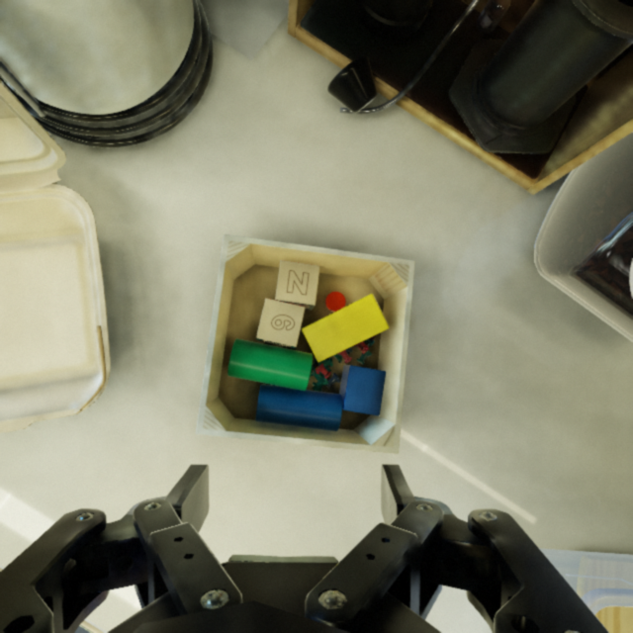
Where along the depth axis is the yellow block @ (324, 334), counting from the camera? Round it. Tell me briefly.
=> About 0.31m.
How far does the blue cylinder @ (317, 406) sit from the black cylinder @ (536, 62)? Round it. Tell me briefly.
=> Best guess: 0.27m.
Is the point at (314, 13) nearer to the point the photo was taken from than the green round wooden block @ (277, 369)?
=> no
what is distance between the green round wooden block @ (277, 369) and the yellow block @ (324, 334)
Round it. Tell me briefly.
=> 0.04m or so.
